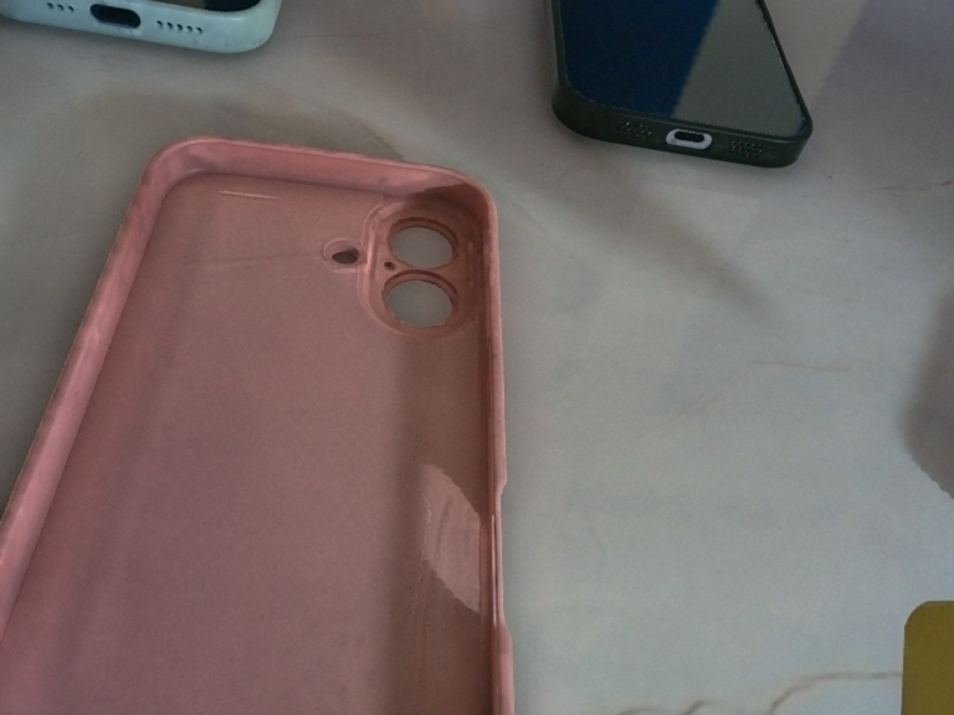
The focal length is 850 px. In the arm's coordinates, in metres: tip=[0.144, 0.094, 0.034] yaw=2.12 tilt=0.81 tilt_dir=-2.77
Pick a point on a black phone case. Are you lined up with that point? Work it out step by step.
Black phone case: at (769, 150)
Going straight down, the gripper lands: below the picture
Gap right in the picture ~ 0.093 m
Gap up in the picture ~ 0.162 m
Picture right, in the arm's axes = (cos(yaw), sin(yaw)) = (cos(2.12), sin(2.12)) = (-0.522, 0.853)
Picture up, in the arm's axes = (-sin(yaw), cos(yaw)) = (-0.853, -0.522)
Move = gap right * picture right + gap up * picture up = 0.093 * (-0.522, 0.853) + 0.162 * (-0.853, -0.522) = (-0.187, -0.005) m
New position = tip + move = (0.144, 0.094) + (-0.187, -0.005) = (-0.043, 0.089) m
Distance to move = sqrt((-0.187)**2 + (-0.005)**2) = 0.187 m
Lined up (within 0.02 m)? 0.187 >= 0.02, so no
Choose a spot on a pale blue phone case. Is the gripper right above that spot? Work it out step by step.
Pale blue phone case: at (258, 27)
Going straight down, the gripper lands: below the picture
Gap right in the picture ~ -0.047 m
Gap up in the picture ~ 0.182 m
Picture right, in the arm's axes = (cos(yaw), sin(yaw)) = (cos(2.12), sin(2.12)) = (-0.522, 0.853)
Picture up, in the arm's axes = (-sin(yaw), cos(yaw)) = (-0.853, -0.522)
Move = gap right * picture right + gap up * picture up = -0.047 * (-0.522, 0.853) + 0.182 * (-0.853, -0.522) = (-0.131, -0.135) m
New position = tip + move = (0.144, 0.094) + (-0.131, -0.135) = (0.013, -0.041) m
Distance to move = sqrt((-0.131)**2 + (-0.135)**2) = 0.188 m
Lined up (within 0.02 m)? 0.188 >= 0.02, so no
